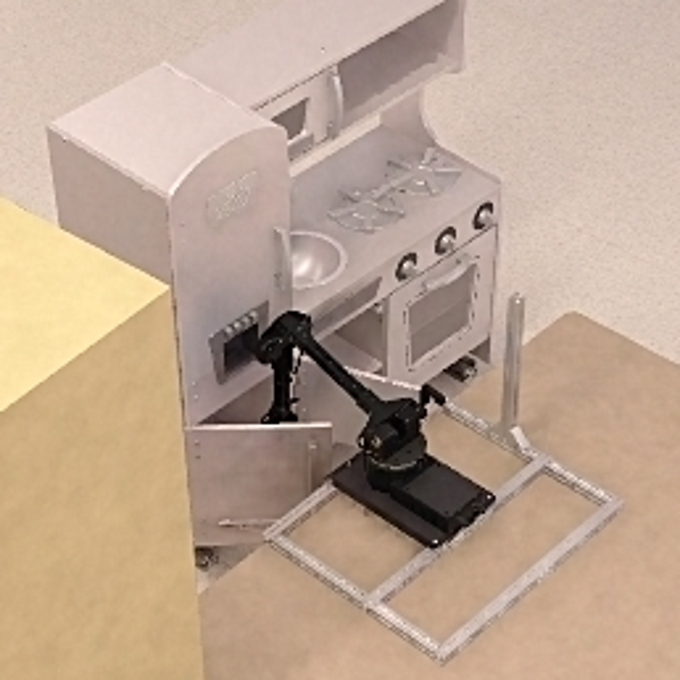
Range to the microwave door @ column 317, row 104?
(1) 16.7 feet
(2) 10.2 feet
Answer: (2)
Tell me how far into the scene the toy fridge @ column 233, row 291 sits, measured from the camera.
(1) 9.8 feet
(2) 3.1 feet
(3) 6.7 feet
(4) 4.6 feet
Answer: (1)
the depth at the point at column 641, row 488?
(1) 9.8 feet
(2) 3.5 feet
(3) 5.9 feet
Answer: (1)
4.1 feet — is the point at column 341, row 565 closer than that to the camera?
(1) No
(2) Yes
Answer: (1)
